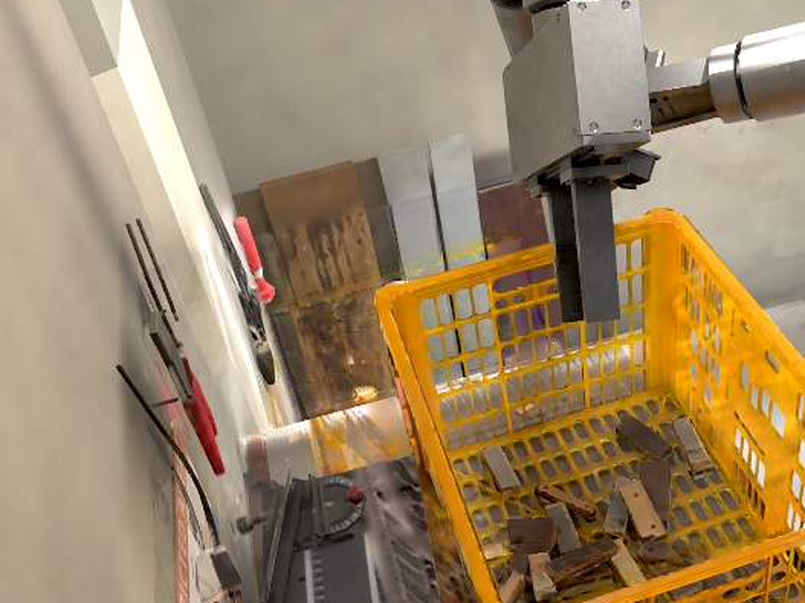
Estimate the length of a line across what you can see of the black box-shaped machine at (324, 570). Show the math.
True size ≈ 14.8 cm
Edge pixels: (264, 582), (432, 551)
Size in pixels = √((432 − 264)² + (582 − 551)²) = 171 px
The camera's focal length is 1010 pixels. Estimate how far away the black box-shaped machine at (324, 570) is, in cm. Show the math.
Distance = focal length × true size / size in pixels = 1010 × 14.8 / 171 = 87.4 cm
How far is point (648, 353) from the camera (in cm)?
108.4
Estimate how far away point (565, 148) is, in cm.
60.5
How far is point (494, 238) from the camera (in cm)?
192.5
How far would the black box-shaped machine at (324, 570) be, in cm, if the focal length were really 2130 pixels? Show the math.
Distance = focal length × true size / size in pixels = 2130 × 14.8 / 171 = 184.4 cm
